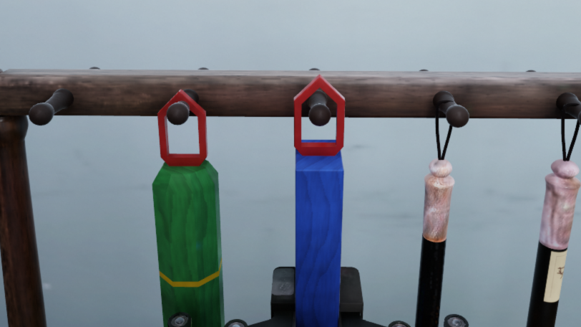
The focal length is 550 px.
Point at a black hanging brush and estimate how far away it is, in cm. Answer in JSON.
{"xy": [435, 230], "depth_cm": 18.3}
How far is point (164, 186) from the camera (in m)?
0.172
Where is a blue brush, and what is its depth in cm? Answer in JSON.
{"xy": [325, 210], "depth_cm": 16.3}
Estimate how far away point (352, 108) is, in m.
0.182
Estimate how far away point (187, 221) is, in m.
0.174
